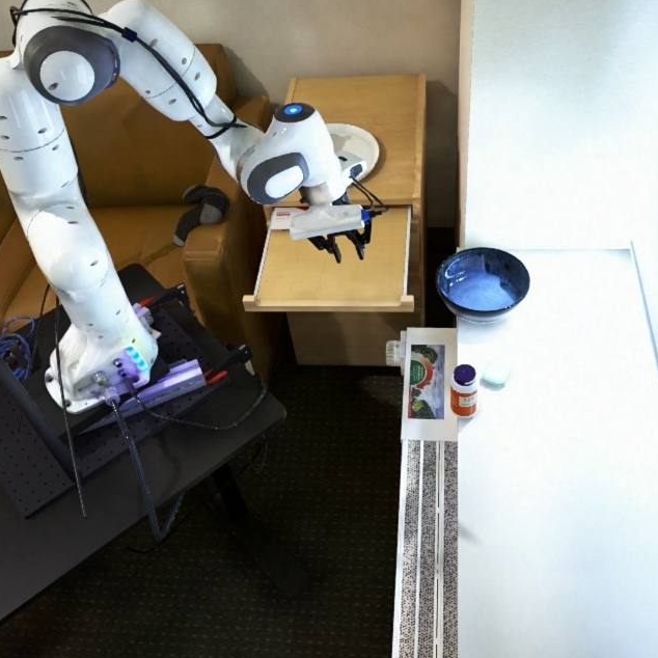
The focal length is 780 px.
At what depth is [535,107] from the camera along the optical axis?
1.42m

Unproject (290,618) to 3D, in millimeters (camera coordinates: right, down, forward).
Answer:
(-99, 738, 1995)

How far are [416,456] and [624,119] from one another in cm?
74.5

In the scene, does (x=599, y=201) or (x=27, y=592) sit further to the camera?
(x=599, y=201)

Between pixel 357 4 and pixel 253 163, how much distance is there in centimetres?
105.7

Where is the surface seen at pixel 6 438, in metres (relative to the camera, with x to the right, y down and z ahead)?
(-0.630, 0.214, 1.526)

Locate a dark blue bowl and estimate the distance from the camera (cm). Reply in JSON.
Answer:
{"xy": [485, 289], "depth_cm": 160.6}

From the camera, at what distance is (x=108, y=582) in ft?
6.94

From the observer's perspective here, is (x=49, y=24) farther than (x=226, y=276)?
No

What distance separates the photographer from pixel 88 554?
1.36 m

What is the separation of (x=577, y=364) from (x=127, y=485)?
86.8 cm

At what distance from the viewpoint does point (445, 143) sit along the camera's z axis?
2.45m

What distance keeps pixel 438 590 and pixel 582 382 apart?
1.505 feet

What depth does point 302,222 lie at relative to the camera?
139.0 cm

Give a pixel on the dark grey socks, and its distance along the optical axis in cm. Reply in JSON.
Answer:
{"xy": [213, 201], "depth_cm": 194.6}

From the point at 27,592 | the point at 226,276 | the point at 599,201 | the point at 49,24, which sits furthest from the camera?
the point at 226,276

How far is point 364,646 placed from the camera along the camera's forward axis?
75.91 inches

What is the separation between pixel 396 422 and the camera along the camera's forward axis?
2346mm

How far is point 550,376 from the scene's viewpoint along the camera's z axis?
1457 millimetres
